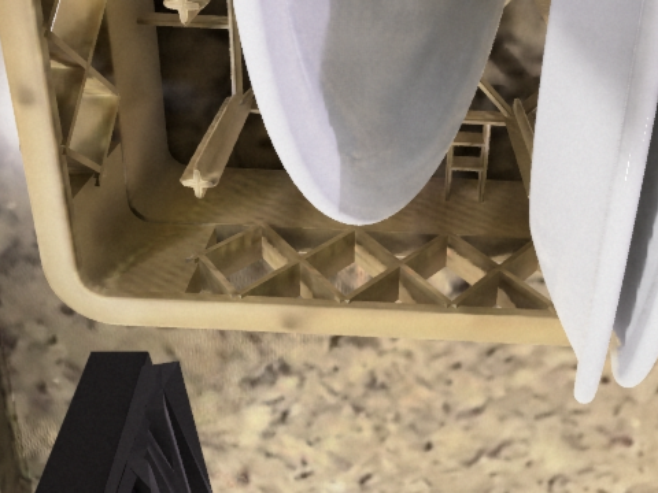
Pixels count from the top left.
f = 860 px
Suppose you drive the end effector forward by 240 millimetres. Would you still come up short of the spot at pixel 88,314? Return a boolean.

false

how far do the fingers have to go forward to get to the spot at pixel 390,358

213 millimetres

At what distance from the camera does the spot at pixel 14,338 appear?

426 millimetres

How far do I shift left or right to line up with the spot at pixel 390,358?

23 millimetres left

